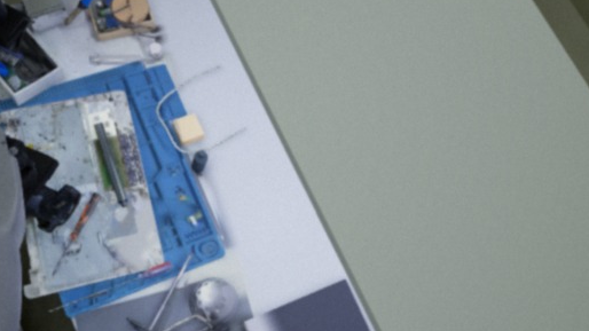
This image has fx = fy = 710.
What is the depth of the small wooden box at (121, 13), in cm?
146.8
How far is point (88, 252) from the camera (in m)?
1.297
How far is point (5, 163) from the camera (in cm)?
101.1
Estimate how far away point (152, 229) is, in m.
1.331
